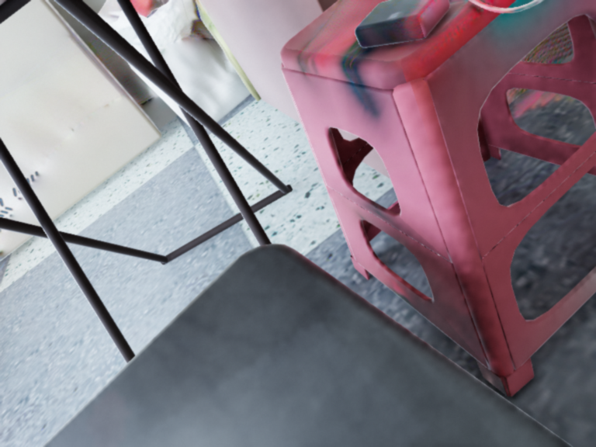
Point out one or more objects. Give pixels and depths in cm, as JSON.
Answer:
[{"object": "red stool", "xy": [468, 241], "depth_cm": 43.5}]

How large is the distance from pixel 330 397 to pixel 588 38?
511 mm

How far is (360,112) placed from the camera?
1.423ft

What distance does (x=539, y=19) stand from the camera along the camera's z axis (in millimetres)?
377

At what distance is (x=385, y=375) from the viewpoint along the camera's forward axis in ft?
1.112

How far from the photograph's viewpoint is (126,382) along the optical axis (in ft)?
1.608

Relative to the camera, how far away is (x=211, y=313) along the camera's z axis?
1.633 feet

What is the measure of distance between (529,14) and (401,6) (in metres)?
0.115

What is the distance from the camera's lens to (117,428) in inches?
17.57

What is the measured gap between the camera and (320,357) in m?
0.381

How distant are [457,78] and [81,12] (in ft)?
1.408

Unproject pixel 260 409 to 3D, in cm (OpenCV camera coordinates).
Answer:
(-3.4, 16.9, 37.5)

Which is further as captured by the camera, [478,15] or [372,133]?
[372,133]

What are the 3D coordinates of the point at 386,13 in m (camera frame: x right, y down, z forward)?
(0.081, -0.191, 0.377)

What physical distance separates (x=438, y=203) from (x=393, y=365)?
168mm

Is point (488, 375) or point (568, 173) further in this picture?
point (488, 375)

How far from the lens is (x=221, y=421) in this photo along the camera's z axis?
0.387 metres

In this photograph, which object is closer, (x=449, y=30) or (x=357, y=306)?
(x=449, y=30)
